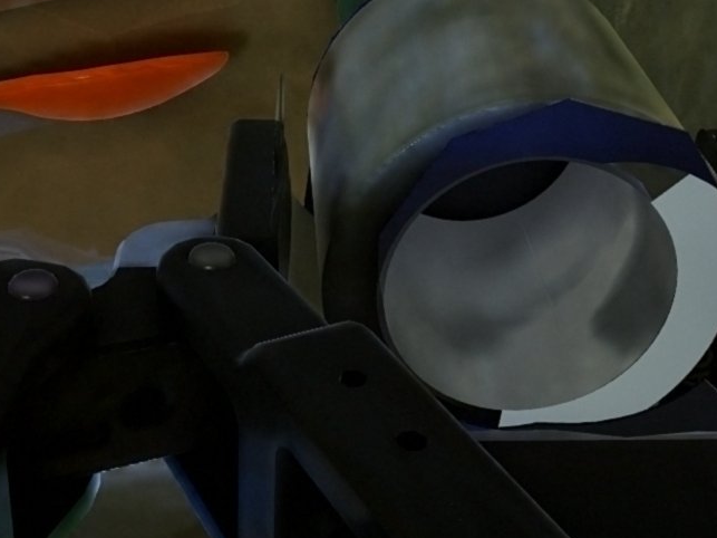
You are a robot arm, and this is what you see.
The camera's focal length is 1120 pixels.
[request] Need depth of the orange spoon at column 107, row 83 from the camera. [cm] Round it. Return JSON.
[reply] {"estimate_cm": 23}
[request] On which side, left or right, of the fingers is the orange spoon at column 107, row 83? Return JSON.
[reply] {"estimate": "left"}
